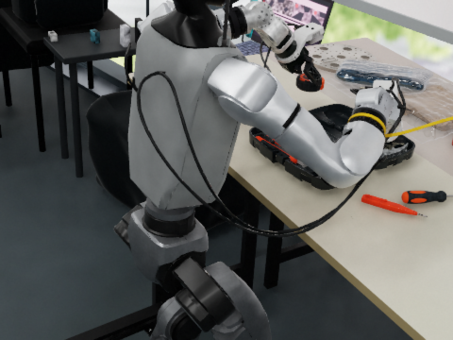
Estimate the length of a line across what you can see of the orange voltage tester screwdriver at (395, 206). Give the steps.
Actual size: about 12.5 cm
Edge pixels: (362, 197), (427, 216)
Apparent size = sqrt((427 - 362)^2 + (216 - 197)^2) = 68 px
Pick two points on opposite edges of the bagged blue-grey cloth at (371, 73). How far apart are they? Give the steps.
Actual size: about 22.9 cm
Edge pixels: (337, 69), (429, 82)
Apparent size = sqrt((429 - 337)^2 + (82 - 69)^2) = 93 px
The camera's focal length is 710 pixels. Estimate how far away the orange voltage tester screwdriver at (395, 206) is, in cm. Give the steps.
Distance = focal length * actual size / apparent size = 710 * 12.5 / 68 = 130.5 cm
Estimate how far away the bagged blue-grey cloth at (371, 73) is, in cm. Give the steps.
Distance = focal length * actual size / apparent size = 710 * 22.9 / 93 = 174.8 cm
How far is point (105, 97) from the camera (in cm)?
253.9
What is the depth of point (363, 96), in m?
1.171
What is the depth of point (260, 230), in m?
1.136
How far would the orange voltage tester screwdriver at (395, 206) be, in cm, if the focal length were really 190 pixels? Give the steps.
Distance = focal length * actual size / apparent size = 190 * 12.5 / 68 = 34.9 cm
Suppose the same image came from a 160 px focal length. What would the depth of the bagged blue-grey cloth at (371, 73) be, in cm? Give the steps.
Distance = focal length * actual size / apparent size = 160 * 22.9 / 93 = 39.4 cm
